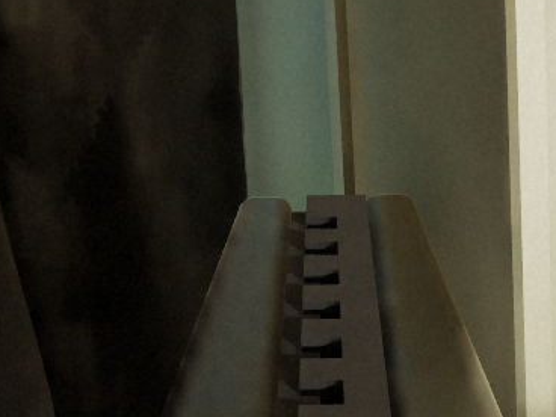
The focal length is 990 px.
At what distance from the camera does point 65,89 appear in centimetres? 42.1 cm
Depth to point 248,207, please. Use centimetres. 6.6 cm
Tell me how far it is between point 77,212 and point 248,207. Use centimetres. 37.1 cm
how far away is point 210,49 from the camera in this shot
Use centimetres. 42.6 cm
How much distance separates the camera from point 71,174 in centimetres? 42.6 cm
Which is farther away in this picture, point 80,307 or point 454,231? point 80,307
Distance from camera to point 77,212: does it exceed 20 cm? yes
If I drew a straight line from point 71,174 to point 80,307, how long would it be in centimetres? 5.8 cm
